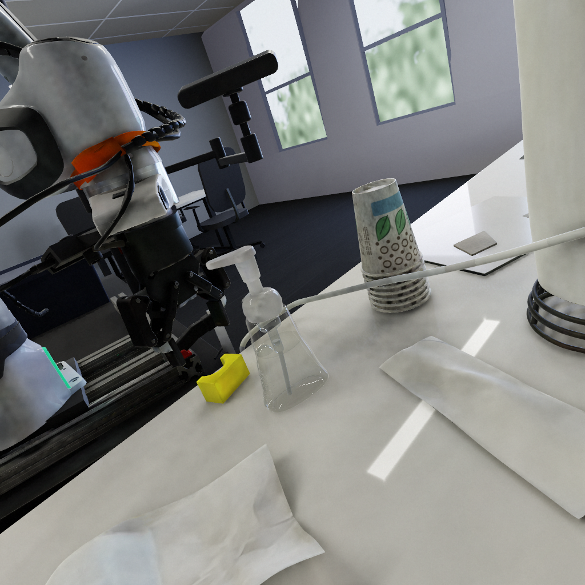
How far is the folded white napkin at pixel 540,443 from where the picture was taken, in cm? Number only.

31.1

What is the distance between the folded white napkin at pixel 540,443 and the black wire paper towel holder at pixel 539,293, measured point to point, in cm? Number only.

22.3

Give me the direct distance from the white power cable at pixel 468,264 to the clear soap pump bottle at pixel 274,345. Report lengths in cm. Number only.

22.1

checking depth order, the black wire paper towel holder at pixel 539,293 or point 309,477 nearer the camera?

point 309,477

